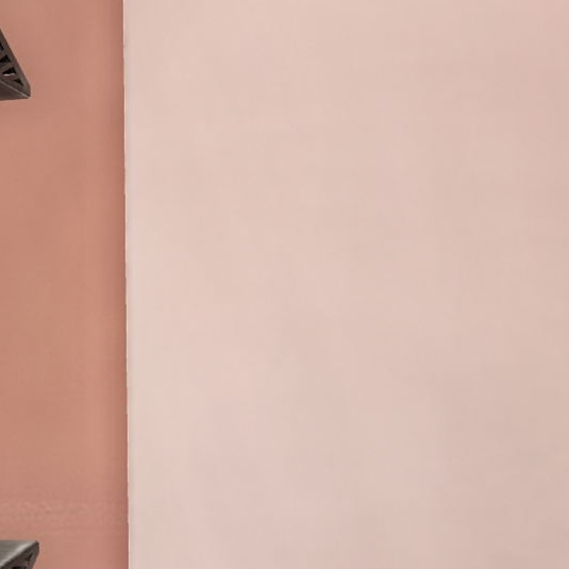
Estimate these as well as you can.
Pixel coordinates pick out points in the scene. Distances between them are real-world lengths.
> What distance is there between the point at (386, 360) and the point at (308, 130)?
6.4 cm.
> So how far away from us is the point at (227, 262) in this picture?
19.0 cm.
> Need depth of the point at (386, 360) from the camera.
18.5 cm.
